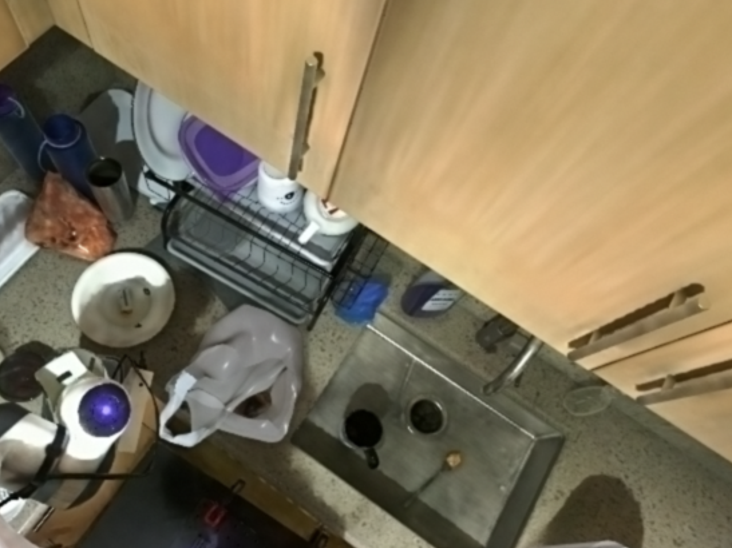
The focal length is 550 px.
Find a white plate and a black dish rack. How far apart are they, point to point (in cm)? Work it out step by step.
White plate: at (138, 273), depth ≈ 128.5 cm
Black dish rack: at (390, 271), depth ≈ 130.4 cm
Offset in the image plane ≈ 59.7 cm
Depth offset = 130.4 − 128.5 = 1.9 cm
Total distance = √(offset in the image plane² + depth offset²) = √(59.7² + 1.9²) = 59.7 cm
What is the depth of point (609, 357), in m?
0.646
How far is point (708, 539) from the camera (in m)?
1.196
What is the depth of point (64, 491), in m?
0.702
